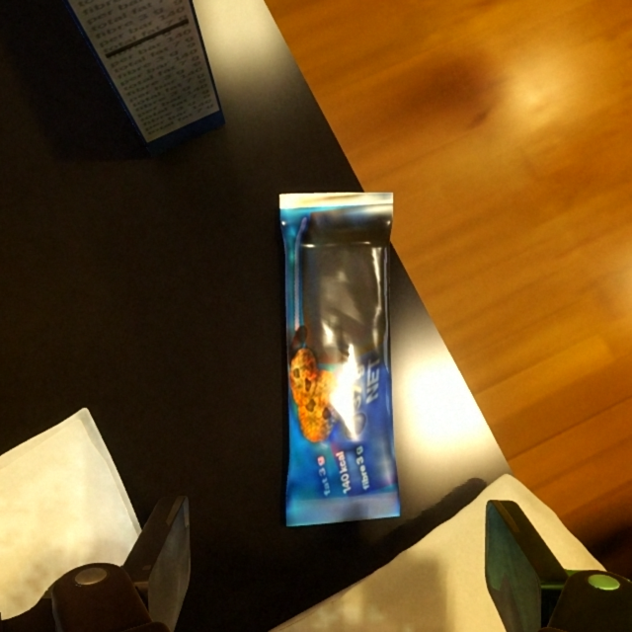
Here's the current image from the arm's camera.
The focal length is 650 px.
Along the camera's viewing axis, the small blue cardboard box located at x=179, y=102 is 0.266 meters out.
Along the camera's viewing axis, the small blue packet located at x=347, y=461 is 0.255 meters out.
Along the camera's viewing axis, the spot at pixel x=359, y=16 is 1.161 meters out.
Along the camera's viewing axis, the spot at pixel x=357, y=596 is 0.215 meters out.
